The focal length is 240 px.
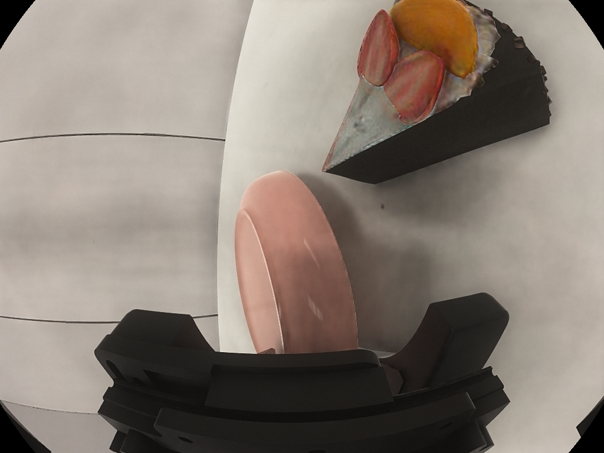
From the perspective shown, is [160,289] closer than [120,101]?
No

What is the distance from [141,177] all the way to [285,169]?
1.109 feet

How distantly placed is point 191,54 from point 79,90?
251 millimetres

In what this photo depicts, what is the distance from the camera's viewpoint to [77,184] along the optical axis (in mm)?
319

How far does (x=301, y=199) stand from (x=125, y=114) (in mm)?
453

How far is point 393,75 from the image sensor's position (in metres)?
0.07

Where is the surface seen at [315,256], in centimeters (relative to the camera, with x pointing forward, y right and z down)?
(11.0, 0.6, 1.4)

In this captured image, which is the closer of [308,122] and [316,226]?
[316,226]

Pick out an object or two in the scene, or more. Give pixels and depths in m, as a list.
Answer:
- pink plate (281, 237): 0.120 m

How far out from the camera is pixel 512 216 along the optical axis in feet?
0.23

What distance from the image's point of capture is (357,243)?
0.15 m

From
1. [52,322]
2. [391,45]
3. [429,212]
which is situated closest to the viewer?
[391,45]

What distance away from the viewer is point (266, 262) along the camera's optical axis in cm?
12.7

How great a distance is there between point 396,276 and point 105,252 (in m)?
0.52

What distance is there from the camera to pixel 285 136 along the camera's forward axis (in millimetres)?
235

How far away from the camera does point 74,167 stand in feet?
1.01

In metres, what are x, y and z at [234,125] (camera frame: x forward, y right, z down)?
(0.408, -0.125, -0.187)

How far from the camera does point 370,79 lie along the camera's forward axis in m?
0.08
